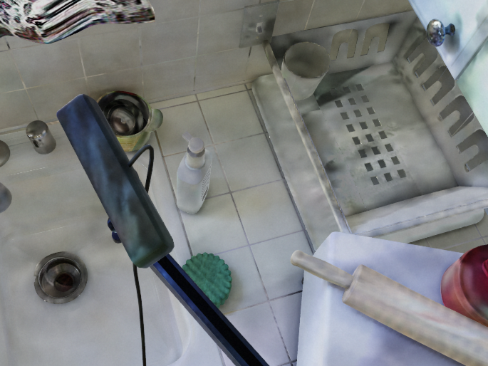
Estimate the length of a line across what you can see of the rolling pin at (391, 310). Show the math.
Physical span ≈ 6.0 cm
Opposite edges: (385, 324), (404, 286)
Span in pixels = √((404 − 385)² + (324 − 286)²) = 42 px
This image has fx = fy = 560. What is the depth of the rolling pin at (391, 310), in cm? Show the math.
Distance = focal length × physical span ÷ span in pixels = 560 × 6.0 ÷ 42 = 80.0 cm
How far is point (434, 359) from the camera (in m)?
0.789
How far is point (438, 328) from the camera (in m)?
0.752
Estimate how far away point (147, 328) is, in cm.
117.3
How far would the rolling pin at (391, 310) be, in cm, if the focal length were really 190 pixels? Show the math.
Distance = focal length × physical span ÷ span in pixels = 190 × 6.0 ÷ 42 = 27.1 cm
